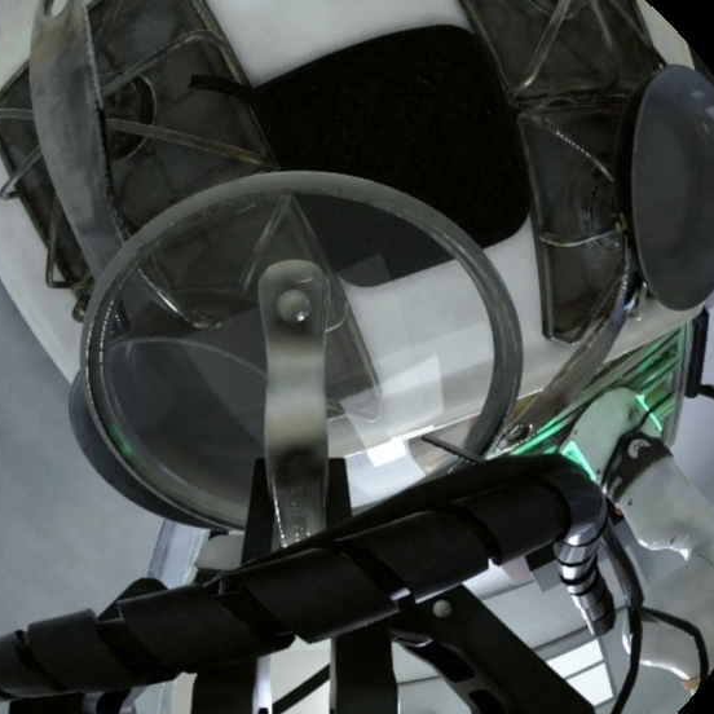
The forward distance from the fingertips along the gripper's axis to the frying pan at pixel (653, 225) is 5.6in.
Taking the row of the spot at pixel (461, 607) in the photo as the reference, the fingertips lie above it.
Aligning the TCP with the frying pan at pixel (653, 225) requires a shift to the right.
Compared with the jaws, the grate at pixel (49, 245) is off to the left.
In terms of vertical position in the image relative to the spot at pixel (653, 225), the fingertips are further down.
